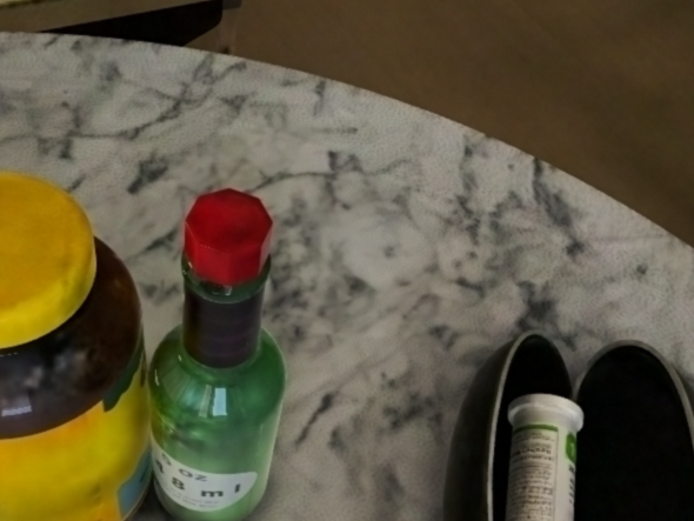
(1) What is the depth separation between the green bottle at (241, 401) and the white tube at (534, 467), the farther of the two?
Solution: 3.2 in.
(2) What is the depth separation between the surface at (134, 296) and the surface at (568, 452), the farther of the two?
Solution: 3.8 in.
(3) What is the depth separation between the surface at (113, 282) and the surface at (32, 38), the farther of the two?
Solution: 10.0 in.
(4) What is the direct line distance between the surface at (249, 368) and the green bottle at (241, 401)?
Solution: 0.5 in.
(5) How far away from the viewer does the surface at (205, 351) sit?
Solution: 10.7 in.
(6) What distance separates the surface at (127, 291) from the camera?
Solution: 11.0 in.
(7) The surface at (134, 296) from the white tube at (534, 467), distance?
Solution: 7.5 in.
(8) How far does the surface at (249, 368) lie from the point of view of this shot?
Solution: 11.3 in.
